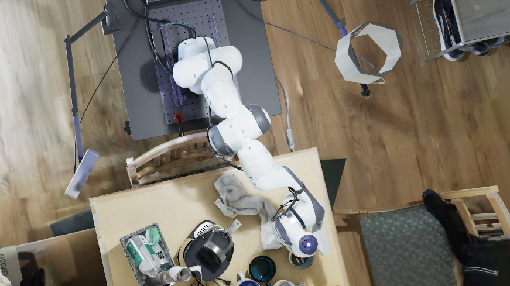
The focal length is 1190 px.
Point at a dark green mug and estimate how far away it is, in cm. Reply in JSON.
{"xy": [262, 274], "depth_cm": 458.7}
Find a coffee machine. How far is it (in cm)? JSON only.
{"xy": [197, 250], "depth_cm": 427.2}
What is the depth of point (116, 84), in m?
5.420
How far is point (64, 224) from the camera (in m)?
5.213
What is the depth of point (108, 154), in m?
5.376
